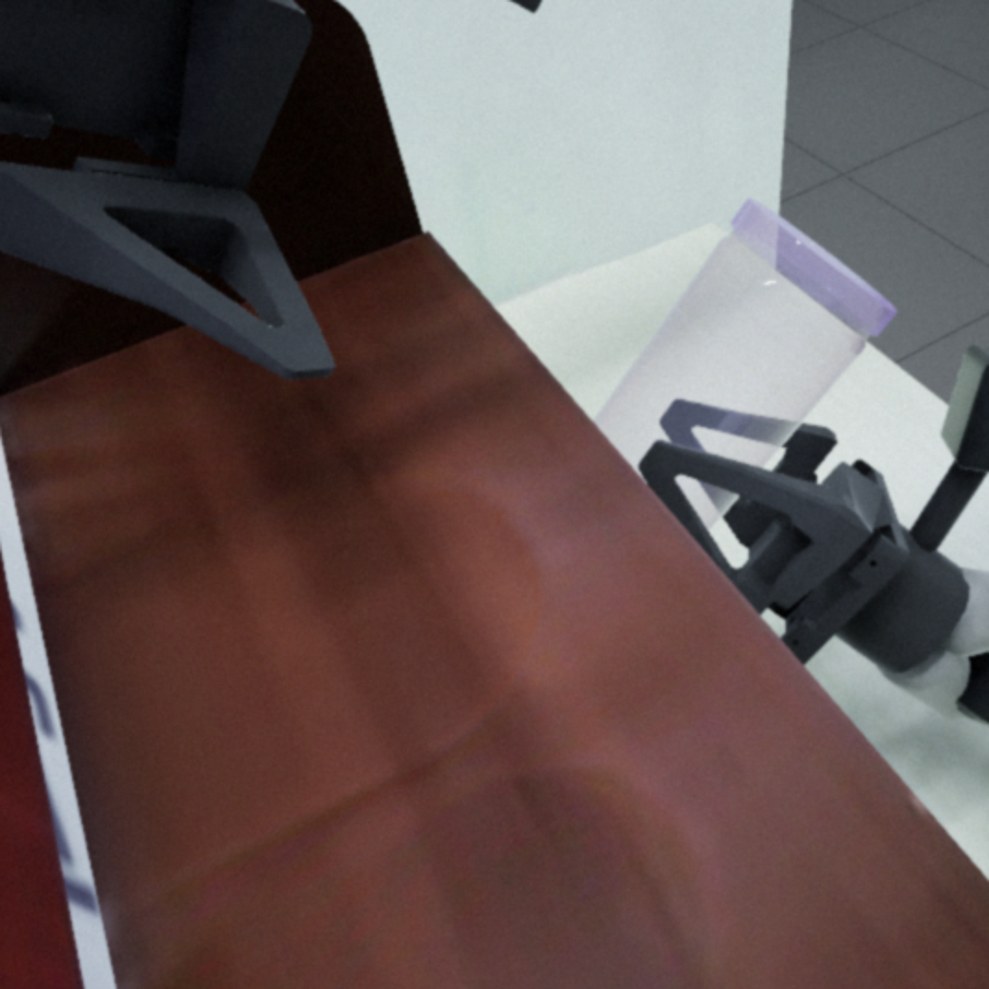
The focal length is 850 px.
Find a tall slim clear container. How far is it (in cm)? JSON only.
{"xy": [708, 376], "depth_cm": 32.0}
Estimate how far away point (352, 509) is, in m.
0.28
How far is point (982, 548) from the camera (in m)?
0.59
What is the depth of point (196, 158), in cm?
22.4
